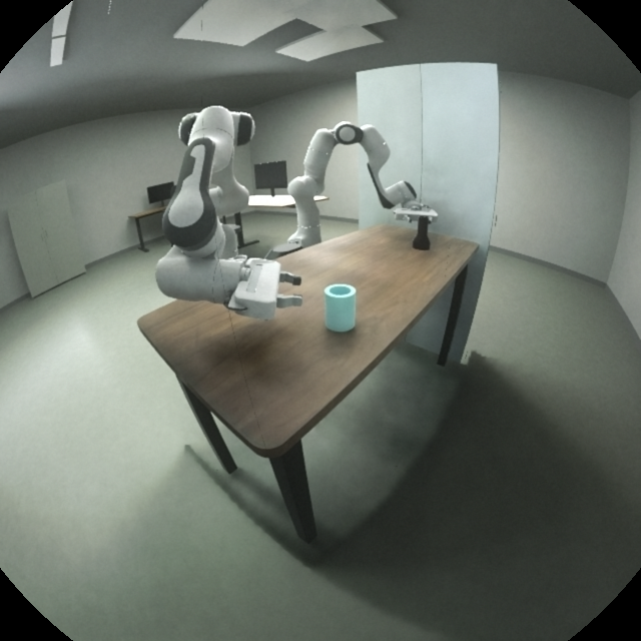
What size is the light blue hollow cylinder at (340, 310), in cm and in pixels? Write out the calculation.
Actual size ≈ 10.0 cm
Opposite edges: (340, 284), (340, 331)
Size in pixels = 331 - 284 = 47 px
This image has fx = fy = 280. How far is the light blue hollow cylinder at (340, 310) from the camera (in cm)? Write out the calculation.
Depth = focal length * actual size / size in pixels = 280 * 10.0 / 47 = 59.6 cm
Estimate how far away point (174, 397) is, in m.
1.406
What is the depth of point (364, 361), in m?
0.495
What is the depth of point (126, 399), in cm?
136.4
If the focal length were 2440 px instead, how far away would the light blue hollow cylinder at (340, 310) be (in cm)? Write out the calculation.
Depth = focal length * actual size / size in pixels = 2440 * 10.0 / 47 = 519.1 cm
